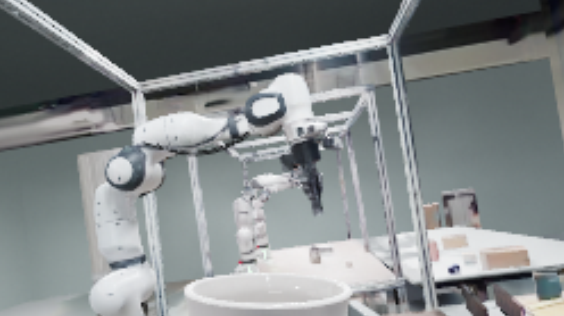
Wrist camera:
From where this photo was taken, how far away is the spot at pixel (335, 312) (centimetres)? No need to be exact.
Around 19 cm.

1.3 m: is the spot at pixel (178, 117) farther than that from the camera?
No.

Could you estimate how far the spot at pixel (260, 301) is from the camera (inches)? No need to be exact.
It's roughly 10 in from the lens.

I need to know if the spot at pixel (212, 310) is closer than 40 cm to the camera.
Yes.

